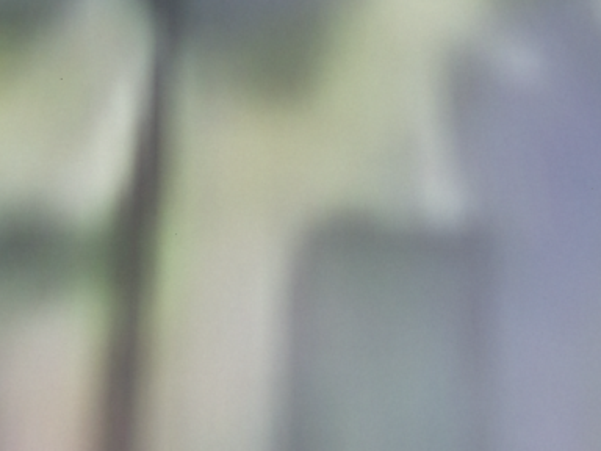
I'd like the distance from the camera to the spot at pixel (590, 154). Tell me briefly. It's roughly 15.6 cm from the lens.
What's the distance from my viewpoint to the spot at pixel (340, 101)? Tell me briefly. That's 16.1 cm.
Quick one: depth of the spot at pixel (335, 69)? Tell me briefly. It's about 16.3 cm away.
Depth reading at the spot at pixel (454, 445)? Tell me briefly. The depth is 14.1 cm.
How long would a straight line from the spot at pixel (340, 101) to the spot at pixel (335, 69) be? Tell me briefly. Looks like 0.6 cm.
distance from camera to the spot at pixel (248, 309)? Tell me briefly. That's 14.8 cm.
How far is the spot at pixel (479, 409) from me, looking through this camera? Tell me briefly. That's 14.2 cm.
